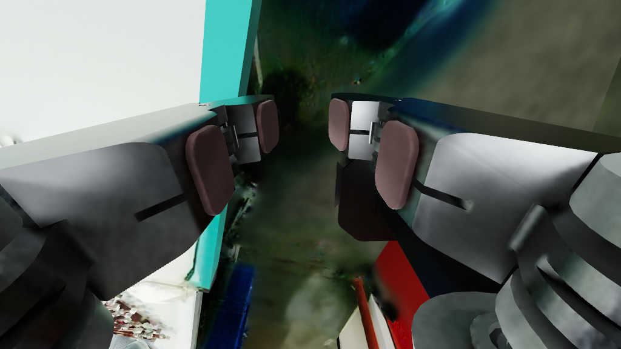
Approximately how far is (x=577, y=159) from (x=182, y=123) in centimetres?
8.9

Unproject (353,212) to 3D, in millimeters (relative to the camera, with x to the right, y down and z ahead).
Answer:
(203, 180, 896)

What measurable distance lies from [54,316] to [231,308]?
1.456 meters

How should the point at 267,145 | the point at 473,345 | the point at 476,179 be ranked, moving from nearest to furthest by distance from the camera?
1. the point at 476,179
2. the point at 473,345
3. the point at 267,145

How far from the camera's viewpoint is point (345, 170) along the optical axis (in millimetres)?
796

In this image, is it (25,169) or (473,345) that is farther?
(473,345)

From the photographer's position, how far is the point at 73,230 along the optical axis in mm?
39

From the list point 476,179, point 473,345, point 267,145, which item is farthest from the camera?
point 267,145

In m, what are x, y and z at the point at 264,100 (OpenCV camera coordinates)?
(-0.028, -0.045, 0.117)

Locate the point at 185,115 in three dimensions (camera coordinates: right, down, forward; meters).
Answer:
(-0.044, -0.021, 0.068)

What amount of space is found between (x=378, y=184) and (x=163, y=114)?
86mm

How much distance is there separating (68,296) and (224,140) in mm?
53

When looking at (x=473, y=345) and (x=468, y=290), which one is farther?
(x=468, y=290)

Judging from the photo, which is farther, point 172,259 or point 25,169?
point 172,259

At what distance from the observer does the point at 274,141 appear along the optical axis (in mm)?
131

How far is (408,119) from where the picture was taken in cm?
6.1

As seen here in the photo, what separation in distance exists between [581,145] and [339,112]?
0.299 ft

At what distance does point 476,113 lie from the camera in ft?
0.202

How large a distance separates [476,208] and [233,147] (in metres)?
0.099

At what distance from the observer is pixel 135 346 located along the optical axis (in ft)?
1.058

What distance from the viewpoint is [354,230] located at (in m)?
0.945

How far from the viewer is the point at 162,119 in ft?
0.206

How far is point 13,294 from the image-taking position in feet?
0.086
